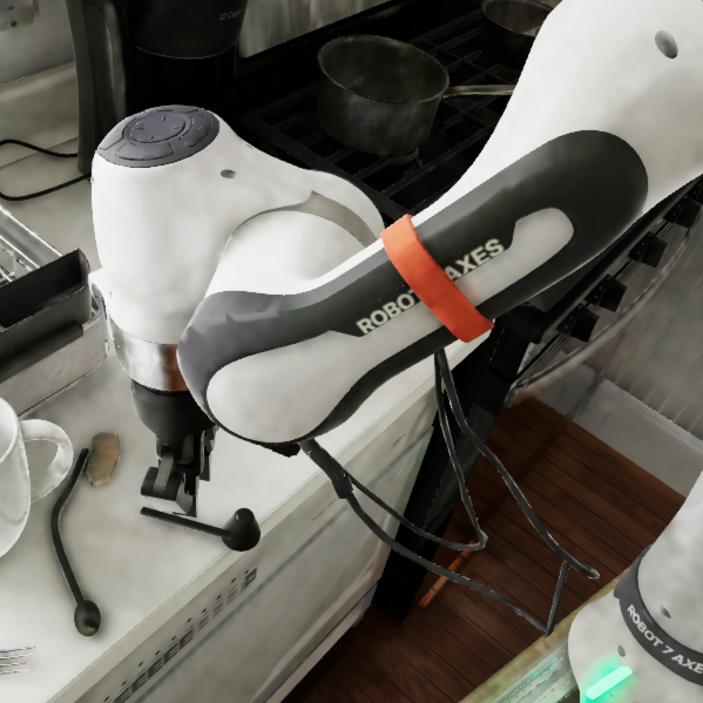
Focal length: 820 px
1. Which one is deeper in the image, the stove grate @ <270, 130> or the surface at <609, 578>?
The surface at <609, 578>
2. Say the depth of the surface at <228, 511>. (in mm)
Roughly 785 millimeters
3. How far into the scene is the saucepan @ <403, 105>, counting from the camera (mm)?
Roughly 1121 millimeters
